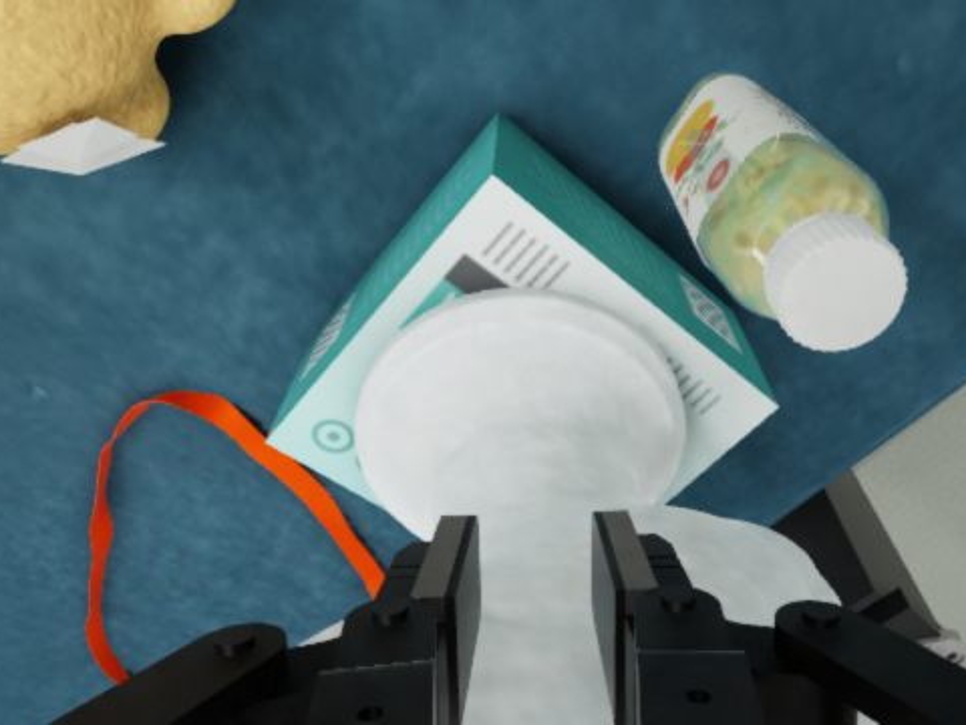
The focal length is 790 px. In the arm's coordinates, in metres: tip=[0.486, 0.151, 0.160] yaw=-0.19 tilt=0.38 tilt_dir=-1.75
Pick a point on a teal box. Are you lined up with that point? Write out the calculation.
Teal box: at (492, 196)
Spot straight below the gripper: (529, 214)
Offset right in the image ≈ -0.013 m
Offset up in the image ≈ 0.007 m
Image right, in the arm's axes = (cos(yaw), sin(yaw)) = (cos(-0.19), sin(-0.19)) = (0.982, -0.189)
Image up, in the arm's axes = (-sin(yaw), cos(yaw)) = (0.189, 0.982)
Move = offset right × image right + offset up × image up = -0.013 × (0.982, -0.189) + 0.007 × (0.189, 0.982) = (-0.011, 0.009) m
Goal = tip + move = (0.486, 0.151) + (-0.011, 0.009) = (0.475, 0.160) m
Length of the move = √((-0.011)² + 0.009²) = 0.014 m
Lined up (within 0.02 m)? 0.014 < 0.02, so yes
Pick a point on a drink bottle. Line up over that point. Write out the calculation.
Drink bottle: at (787, 176)
Spot straight below the gripper: (529, 214)
Offset right in the image ≈ 0.085 m
Offset up in the image ≈ 0.030 m
Image right, in the arm's axes = (cos(yaw), sin(yaw)) = (cos(-0.19), sin(-0.19)) = (0.982, -0.189)
Image up, in the arm's axes = (-sin(yaw), cos(yaw)) = (0.189, 0.982)
Move = offset right × image right + offset up × image up = 0.085 × (0.982, -0.189) + 0.030 × (0.189, 0.982) = (0.089, 0.013) m
Goal = tip + move = (0.486, 0.151) + (0.089, 0.013) = (0.575, 0.164) m
Length of the move = √(0.089² + 0.013²) = 0.090 m
Already lined up (within 0.02 m)? 0.090 ≥ 0.02, so no
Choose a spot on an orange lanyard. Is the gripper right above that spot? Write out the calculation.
Orange lanyard: at (256, 446)
Spot straight below the gripper: (529, 214)
Offset right in the image ≈ -0.159 m
Offset up in the image ≈ -0.175 m
Image right, in the arm's axes = (cos(yaw), sin(yaw)) = (cos(-0.19), sin(-0.19)) = (0.982, -0.189)
Image up, in the arm's axes = (-sin(yaw), cos(yaw)) = (0.189, 0.982)
Move = offset right × image right + offset up × image up = -0.159 × (0.982, -0.189) + (-0.175) × (0.189, 0.982) = (-0.189, -0.142) m
Goal = tip + move = (0.486, 0.151) + (-0.189, -0.142) = (0.297, 0.009) m
Length of the move = √((-0.189)² + (-0.142)²) = 0.236 m
Lined up (within 0.02 m)? 0.236 ≥ 0.02, so no
